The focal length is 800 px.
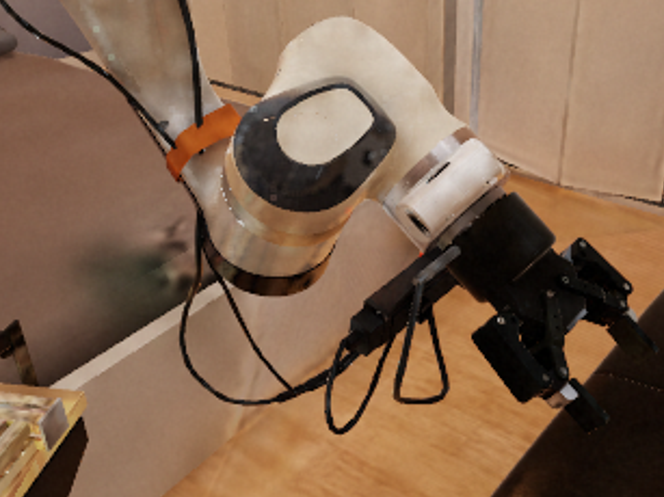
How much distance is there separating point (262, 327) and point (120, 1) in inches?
51.62

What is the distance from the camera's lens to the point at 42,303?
154.2 centimetres

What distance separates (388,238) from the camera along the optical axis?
7.223ft

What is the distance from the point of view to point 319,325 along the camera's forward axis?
204.0cm

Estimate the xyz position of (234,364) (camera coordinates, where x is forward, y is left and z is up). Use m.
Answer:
(1.807, 0.215, -0.258)

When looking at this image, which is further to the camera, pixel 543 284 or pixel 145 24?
pixel 145 24

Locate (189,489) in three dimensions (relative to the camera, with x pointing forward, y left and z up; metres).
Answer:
(1.751, 0.307, -0.522)

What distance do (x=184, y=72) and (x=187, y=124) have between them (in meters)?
0.042

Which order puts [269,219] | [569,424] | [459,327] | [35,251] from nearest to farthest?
[269,219] → [569,424] → [35,251] → [459,327]

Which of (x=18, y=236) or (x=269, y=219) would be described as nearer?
(x=269, y=219)

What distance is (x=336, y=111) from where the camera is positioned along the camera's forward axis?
532 mm

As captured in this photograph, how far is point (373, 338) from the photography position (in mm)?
593

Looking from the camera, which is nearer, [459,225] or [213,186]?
[459,225]

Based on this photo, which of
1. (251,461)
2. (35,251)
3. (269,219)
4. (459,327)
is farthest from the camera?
(459,327)

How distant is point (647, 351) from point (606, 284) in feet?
0.206

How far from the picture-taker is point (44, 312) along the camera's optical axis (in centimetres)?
152.0

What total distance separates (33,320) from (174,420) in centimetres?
36.3

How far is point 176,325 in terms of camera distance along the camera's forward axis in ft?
5.331

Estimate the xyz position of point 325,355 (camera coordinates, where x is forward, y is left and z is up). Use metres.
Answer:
(2.103, 0.016, -0.280)

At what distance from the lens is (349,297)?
6.957 ft

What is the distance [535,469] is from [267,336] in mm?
866

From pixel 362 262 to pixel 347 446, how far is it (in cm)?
51.2

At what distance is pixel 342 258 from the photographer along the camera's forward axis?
2045mm
